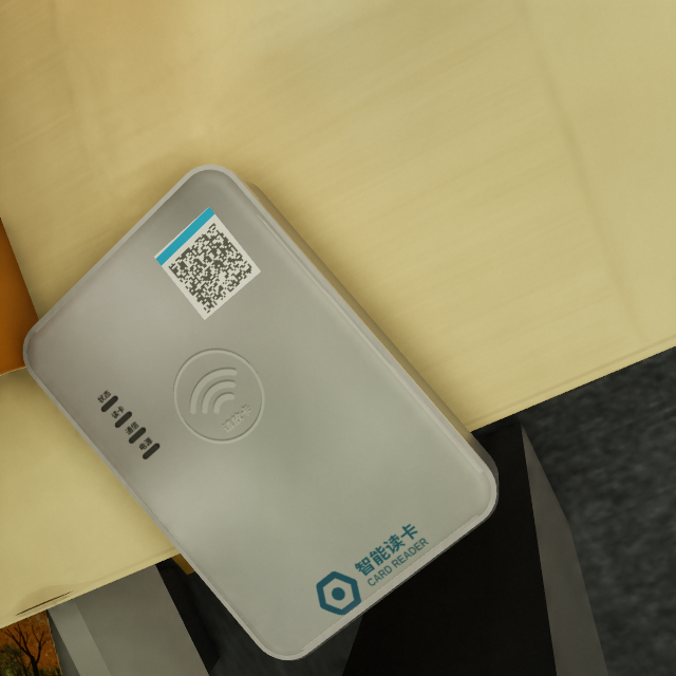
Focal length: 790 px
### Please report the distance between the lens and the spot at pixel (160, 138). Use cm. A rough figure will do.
It's about 24 cm away.

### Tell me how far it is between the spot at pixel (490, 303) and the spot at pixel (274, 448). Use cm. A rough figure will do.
It's about 7 cm.

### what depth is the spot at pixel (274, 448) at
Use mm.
Approximately 220 mm.

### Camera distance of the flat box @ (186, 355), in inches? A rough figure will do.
9 in.

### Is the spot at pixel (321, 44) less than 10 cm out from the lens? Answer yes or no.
no

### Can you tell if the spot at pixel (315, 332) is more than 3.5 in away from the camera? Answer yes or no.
yes

